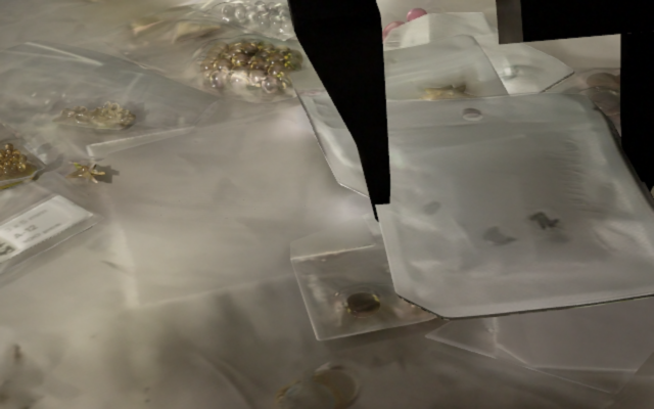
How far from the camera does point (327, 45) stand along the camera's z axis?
32.9 centimetres

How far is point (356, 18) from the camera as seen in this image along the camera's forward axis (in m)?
0.325

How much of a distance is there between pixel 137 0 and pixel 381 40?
0.337m

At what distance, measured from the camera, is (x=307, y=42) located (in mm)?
328

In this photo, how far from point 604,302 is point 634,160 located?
0.062m

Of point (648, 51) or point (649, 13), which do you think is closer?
point (649, 13)

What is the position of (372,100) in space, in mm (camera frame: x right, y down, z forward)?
(11, -25, 346)

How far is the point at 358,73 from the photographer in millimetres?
338

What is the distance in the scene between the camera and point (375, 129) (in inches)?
13.94

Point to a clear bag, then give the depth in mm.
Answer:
(42,207), 476 mm

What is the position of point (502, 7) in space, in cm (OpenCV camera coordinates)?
(3.4, -3.8, 27.3)

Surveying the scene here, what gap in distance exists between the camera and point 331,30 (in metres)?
0.326

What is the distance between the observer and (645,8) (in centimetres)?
25.7

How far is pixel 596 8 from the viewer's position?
10.11 inches

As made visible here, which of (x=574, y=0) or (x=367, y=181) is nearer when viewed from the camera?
(x=574, y=0)

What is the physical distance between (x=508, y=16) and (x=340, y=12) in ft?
0.221

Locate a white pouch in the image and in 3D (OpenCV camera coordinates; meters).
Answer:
(529, 212), at (0.054, 0.002, 0.374)

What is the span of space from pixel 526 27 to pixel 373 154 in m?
0.110

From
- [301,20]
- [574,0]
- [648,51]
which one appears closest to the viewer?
[574,0]
